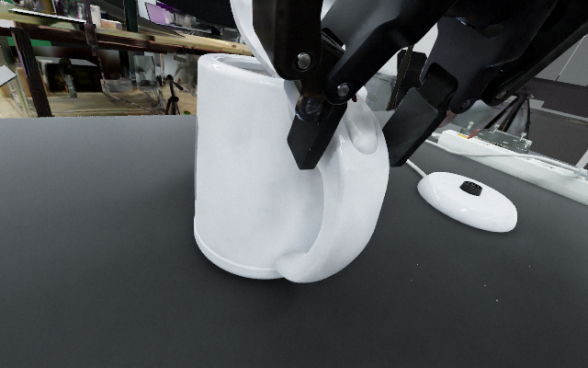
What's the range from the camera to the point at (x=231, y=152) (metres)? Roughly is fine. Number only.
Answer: 0.16
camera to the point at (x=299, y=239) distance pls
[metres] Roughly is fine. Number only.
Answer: 0.20
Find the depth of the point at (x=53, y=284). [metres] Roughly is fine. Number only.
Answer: 0.18
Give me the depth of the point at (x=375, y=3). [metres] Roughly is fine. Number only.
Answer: 0.07
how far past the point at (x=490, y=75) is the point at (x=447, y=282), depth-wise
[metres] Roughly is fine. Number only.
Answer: 0.15
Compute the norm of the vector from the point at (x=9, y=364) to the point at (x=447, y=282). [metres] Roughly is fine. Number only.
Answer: 0.32
